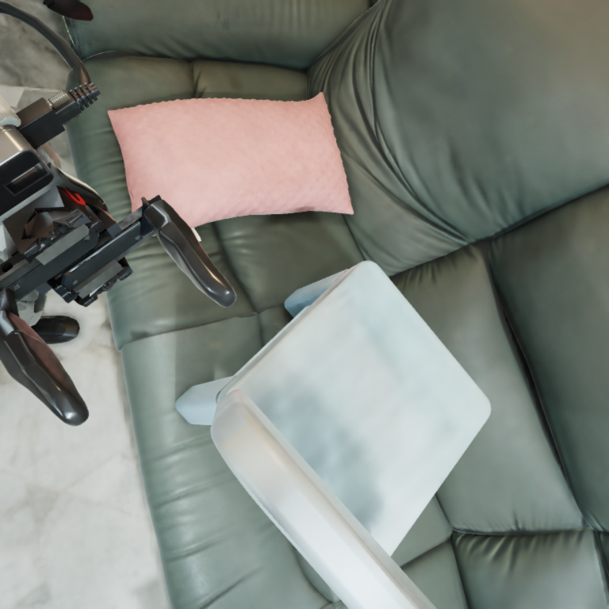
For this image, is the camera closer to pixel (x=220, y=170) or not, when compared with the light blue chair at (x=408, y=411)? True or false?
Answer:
False
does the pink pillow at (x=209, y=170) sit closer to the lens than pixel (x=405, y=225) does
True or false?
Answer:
True
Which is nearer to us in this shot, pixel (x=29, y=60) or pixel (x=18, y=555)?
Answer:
Pixel (x=18, y=555)
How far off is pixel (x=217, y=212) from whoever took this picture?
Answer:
Approx. 34.0 inches
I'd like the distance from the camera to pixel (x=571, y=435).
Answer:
Approx. 30.7 inches
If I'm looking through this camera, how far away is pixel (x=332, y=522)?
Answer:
Approx. 8.4 inches
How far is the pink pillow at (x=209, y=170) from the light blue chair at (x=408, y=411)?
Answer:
Approx. 21.0 inches
